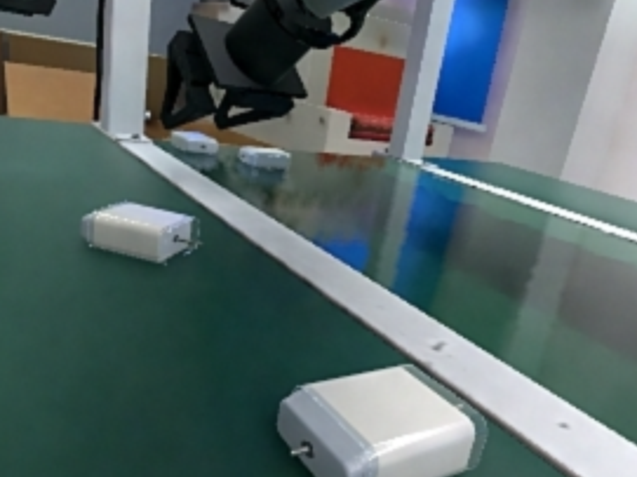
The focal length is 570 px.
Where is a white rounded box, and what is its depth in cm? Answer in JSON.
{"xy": [156, 240], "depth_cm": 30.6}
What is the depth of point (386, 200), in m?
0.596
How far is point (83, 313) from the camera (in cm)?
24.4
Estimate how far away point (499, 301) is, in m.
0.355
